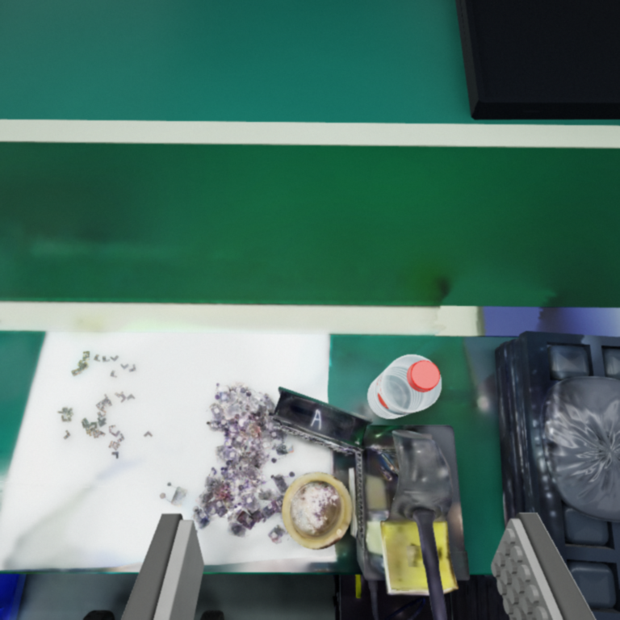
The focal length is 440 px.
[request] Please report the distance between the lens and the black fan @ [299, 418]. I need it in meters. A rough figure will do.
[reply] approx. 0.54 m
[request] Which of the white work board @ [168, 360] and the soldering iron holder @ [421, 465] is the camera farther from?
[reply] the white work board
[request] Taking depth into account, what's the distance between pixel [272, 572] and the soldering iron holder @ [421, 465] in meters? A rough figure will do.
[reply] approx. 0.27 m
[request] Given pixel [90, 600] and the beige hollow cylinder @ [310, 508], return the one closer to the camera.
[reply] the beige hollow cylinder @ [310, 508]
